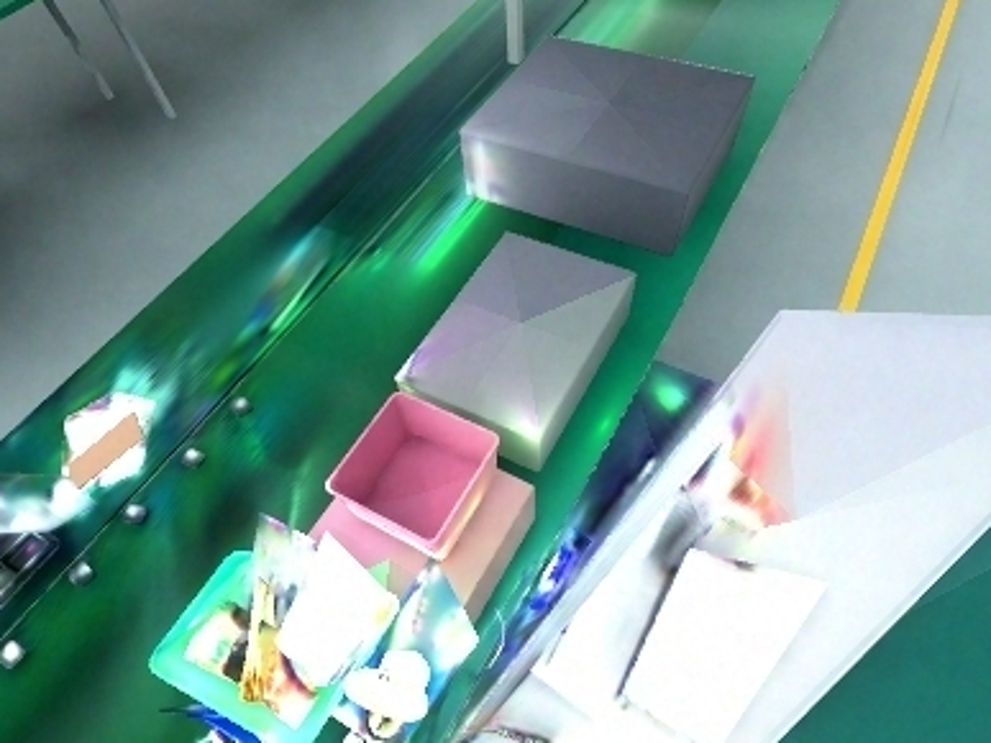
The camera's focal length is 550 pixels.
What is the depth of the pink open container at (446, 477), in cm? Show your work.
Actual size ≈ 22.6 cm
Opposite edges: (361, 435), (478, 505)
Apparent size = √((478 - 361)² + (505 - 435)²) = 136 px
Depth = focal length · actual size / apparent size = 550 · 22.6 / 136 = 91.4 cm
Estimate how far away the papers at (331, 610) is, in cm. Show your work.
Actual size ≈ 17.0 cm
Opposite edges: (296, 660), (362, 566)
Apparent size = √((362 - 296)² + (660 - 566)²) = 115 px
Depth = focal length · actual size / apparent size = 550 · 17.0 / 115 = 81.3 cm
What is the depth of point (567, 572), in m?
1.074
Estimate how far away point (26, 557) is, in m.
1.126
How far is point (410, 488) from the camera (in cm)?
97.4
